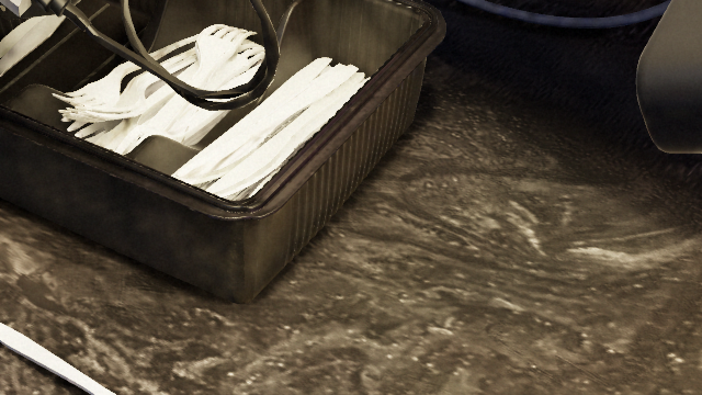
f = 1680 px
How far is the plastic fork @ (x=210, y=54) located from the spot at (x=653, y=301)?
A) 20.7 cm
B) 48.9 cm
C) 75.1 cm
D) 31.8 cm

D) 31.8 cm

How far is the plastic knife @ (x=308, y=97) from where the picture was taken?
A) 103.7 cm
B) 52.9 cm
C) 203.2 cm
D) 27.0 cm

A) 103.7 cm

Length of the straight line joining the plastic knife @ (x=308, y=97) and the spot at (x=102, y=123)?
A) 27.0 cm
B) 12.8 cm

B) 12.8 cm

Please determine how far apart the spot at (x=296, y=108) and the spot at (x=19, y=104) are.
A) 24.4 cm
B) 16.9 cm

B) 16.9 cm

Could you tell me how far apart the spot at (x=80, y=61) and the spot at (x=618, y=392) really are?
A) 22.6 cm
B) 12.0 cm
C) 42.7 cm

C) 42.7 cm

